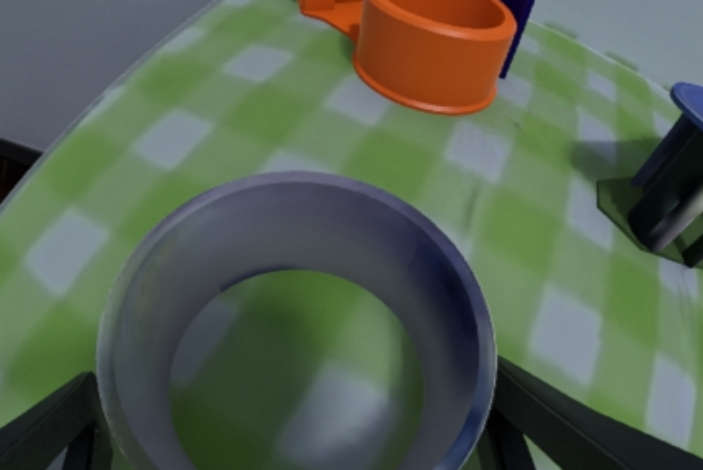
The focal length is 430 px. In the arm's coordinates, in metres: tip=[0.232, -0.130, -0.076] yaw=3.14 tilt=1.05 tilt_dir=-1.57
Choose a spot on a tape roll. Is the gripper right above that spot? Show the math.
Tape roll: pixel (360, 226)
Where the gripper would land: (289, 410)
Offset right in the picture: about 0.021 m
Offset up in the picture: about 0.041 m
Picture right, in the arm's axes = (cos(yaw), sin(yaw)) = (cos(3.14), sin(3.14)) = (-1.000, 0.002)
Picture up, in the arm's axes = (-sin(yaw), cos(yaw)) = (-0.002, -1.000)
Move = offset right * picture right + offset up * picture up = 0.021 * (-1.000, 0.002) + 0.041 * (-0.002, -1.000) = (-0.021, -0.041) m
New position = tip + move = (0.232, -0.130) + (-0.021, -0.041) = (0.211, -0.171) m
Distance to move = sqrt((-0.021)^2 + (-0.041)^2) = 0.046 m
Lined up (within 0.02 m)? 0.046 >= 0.02, so no
